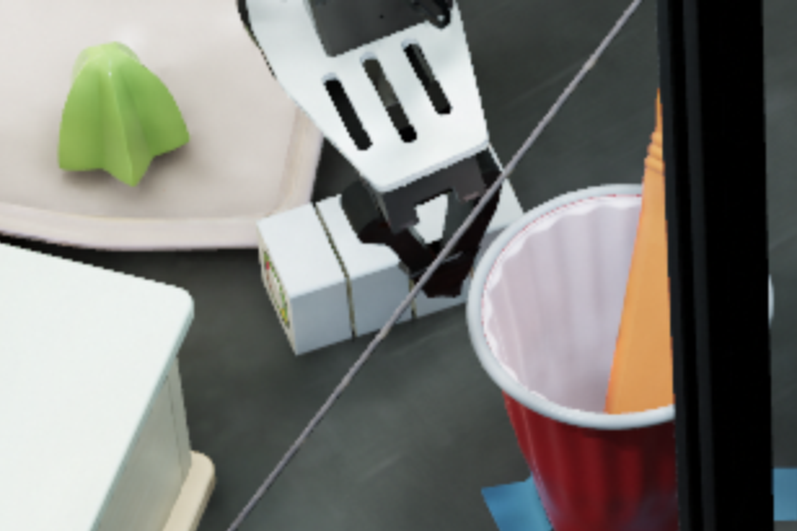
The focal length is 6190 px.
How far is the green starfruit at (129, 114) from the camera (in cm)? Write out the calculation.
Physical span ~ 4.6 cm
Opposite edges: (67, 100), (186, 127)
Span in pixels = sqrt((186 - 67)**2 + (127 - 100)**2) = 122 px
Depth = focal length * physical span / span in pixels = 6190 * 4.6 / 122 = 233.4 cm
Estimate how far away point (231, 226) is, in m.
2.246
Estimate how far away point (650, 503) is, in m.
2.130
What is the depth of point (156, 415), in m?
2.130
